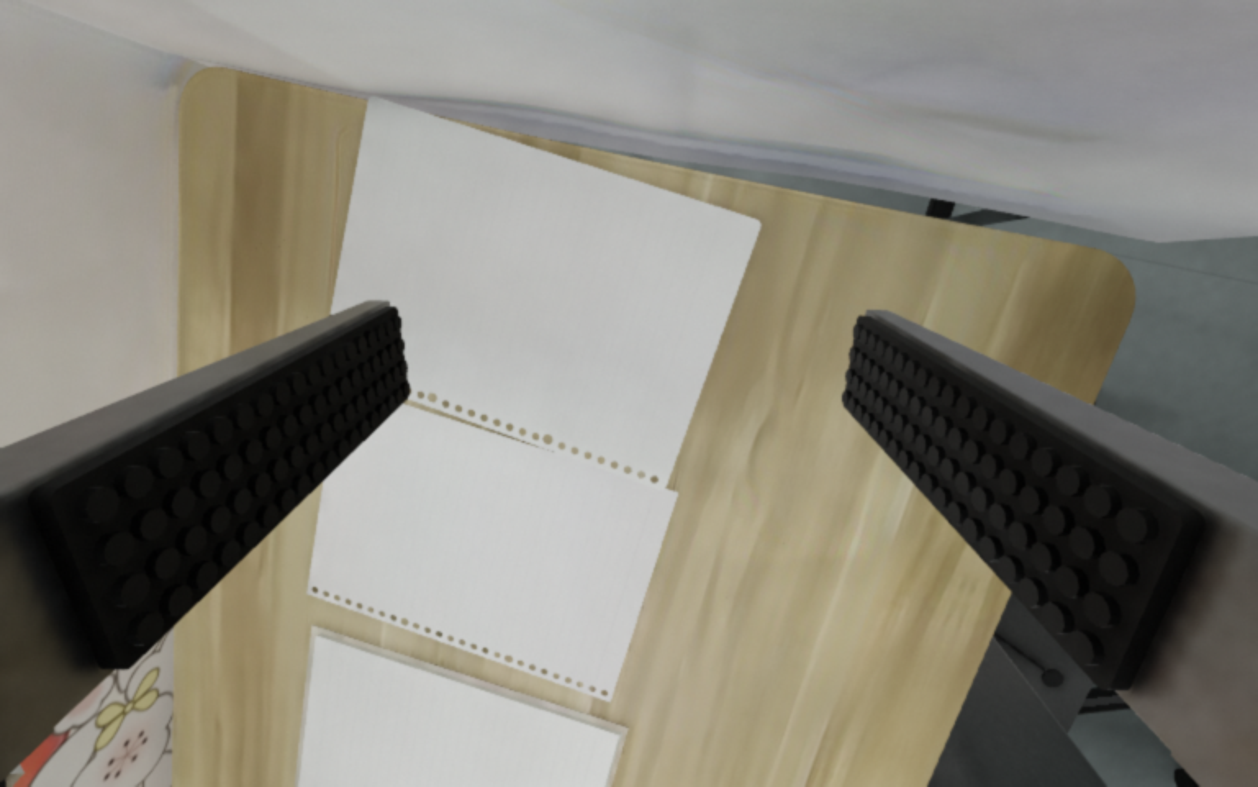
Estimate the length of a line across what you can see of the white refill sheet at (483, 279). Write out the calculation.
Physical span ~ 25.5 cm
Edges: (344, 233), (713, 356)
Span in the image = sqrt((713 - 344)**2 + (356 - 233)**2) = 389 px
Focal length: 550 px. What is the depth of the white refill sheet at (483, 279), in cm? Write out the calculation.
Distance from the camera = focal length * physical span / span in the image = 550 * 25.5 / 389 = 36.1 cm
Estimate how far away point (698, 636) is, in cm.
39.3
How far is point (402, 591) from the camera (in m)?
0.42
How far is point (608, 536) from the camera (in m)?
0.38
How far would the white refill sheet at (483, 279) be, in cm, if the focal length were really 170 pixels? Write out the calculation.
Distance from the camera = focal length * physical span / span in the image = 170 * 25.5 / 389 = 11.1 cm
